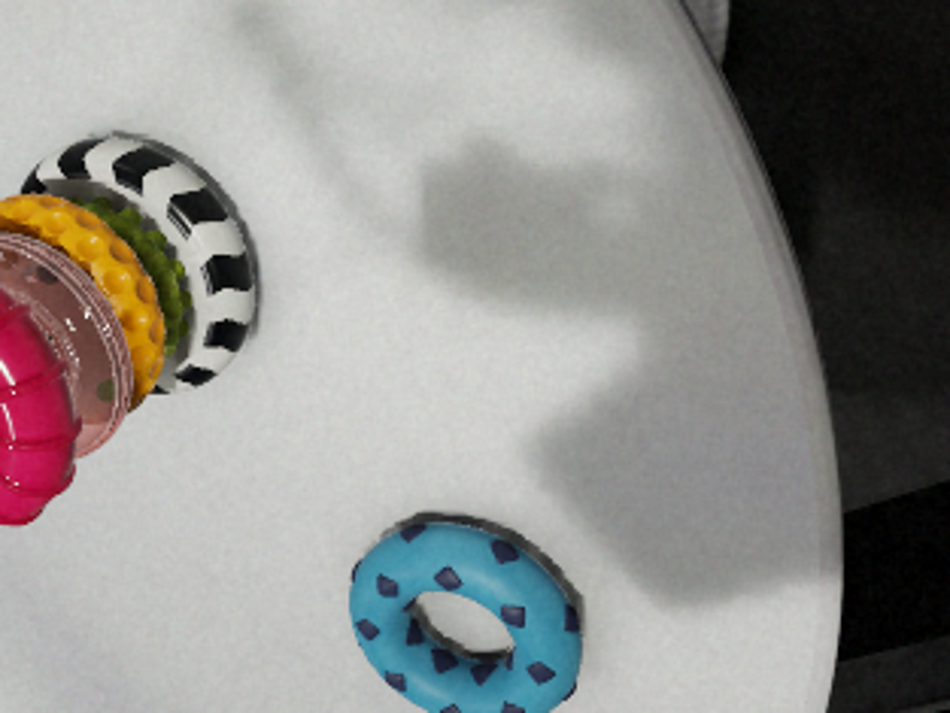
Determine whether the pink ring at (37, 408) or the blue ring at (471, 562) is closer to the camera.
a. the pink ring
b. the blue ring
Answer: a. the pink ring
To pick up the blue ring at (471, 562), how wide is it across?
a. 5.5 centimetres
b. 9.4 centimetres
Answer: b. 9.4 centimetres
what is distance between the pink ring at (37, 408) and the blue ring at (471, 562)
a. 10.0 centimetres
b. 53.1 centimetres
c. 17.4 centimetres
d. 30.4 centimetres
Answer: c. 17.4 centimetres
